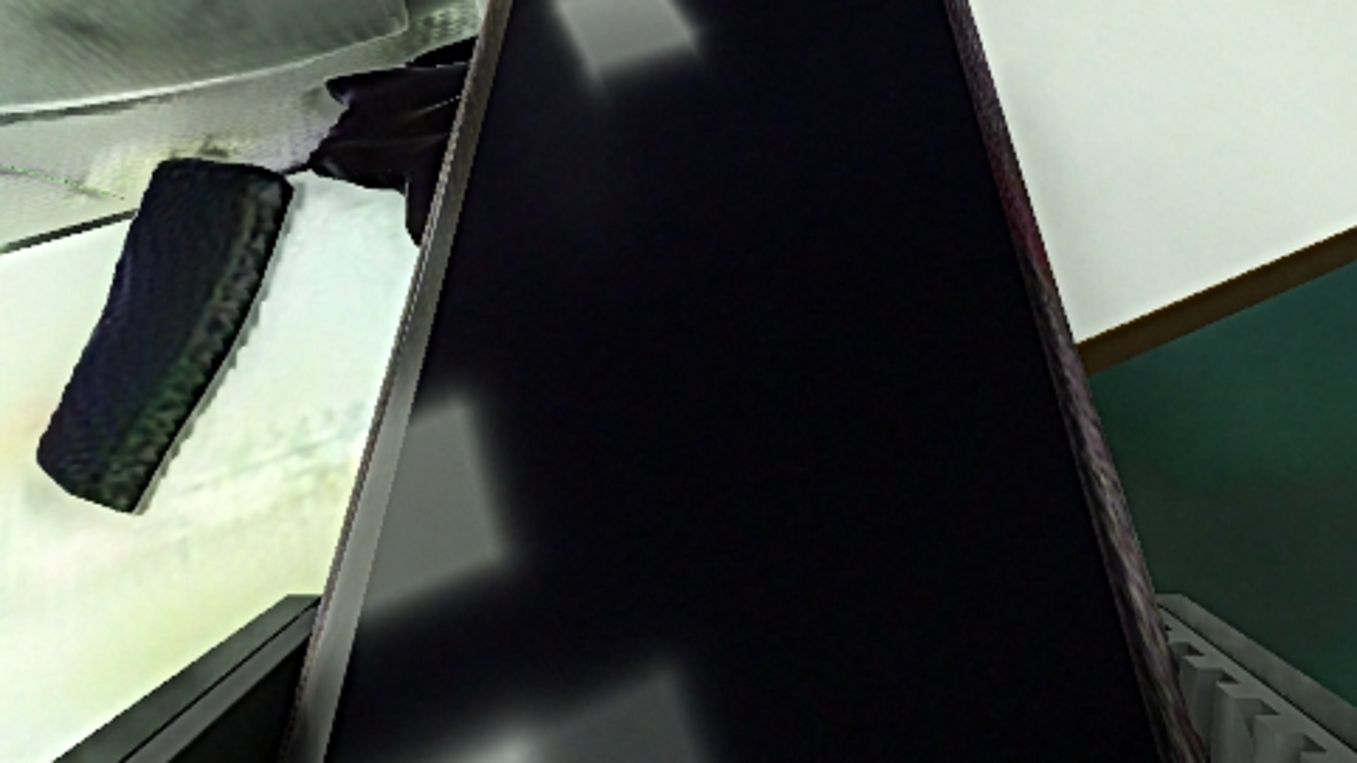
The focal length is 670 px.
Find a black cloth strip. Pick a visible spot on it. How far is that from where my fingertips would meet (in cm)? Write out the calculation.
Where the fingertips would meet: pixel (735, 658), depth ≈ 6.9 cm
Black cloth strip: pixel (223, 249), depth ≈ 14.3 cm
Forward = object depth - fingertip depth = 14.3 - 6.9 = 7.4 cm
Right of the fingertips ≈ -10.6 cm
Down from the fingertips ≈ -5.1 cm
Distance = sqrt(forward^2 + right^2 + down^2) = sqrt(7.4^2 + (-10.6)^2 + (-5.1)^2) = 13.9 cm
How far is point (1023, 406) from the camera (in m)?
0.072
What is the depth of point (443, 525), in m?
0.066
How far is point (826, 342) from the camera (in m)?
0.076
